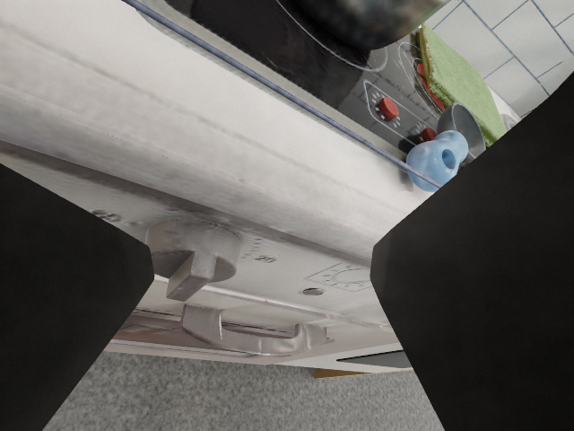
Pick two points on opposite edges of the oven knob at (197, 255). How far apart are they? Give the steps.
Real size ≈ 2.8 cm
Opposite edges: (179, 219), (210, 282)
Size in pixels = √((210 − 179)² + (282 − 219)²) = 70 px
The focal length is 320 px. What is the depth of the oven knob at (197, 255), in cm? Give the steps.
Distance from the camera = focal length × real size / size in pixels = 320 × 2.8 / 70 = 12.8 cm
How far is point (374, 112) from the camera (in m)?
0.16
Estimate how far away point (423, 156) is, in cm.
14.4
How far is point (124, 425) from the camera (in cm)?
56.3
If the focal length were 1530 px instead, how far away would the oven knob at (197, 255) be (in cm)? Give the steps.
Distance from the camera = focal length × real size / size in pixels = 1530 × 2.8 / 70 = 61.2 cm
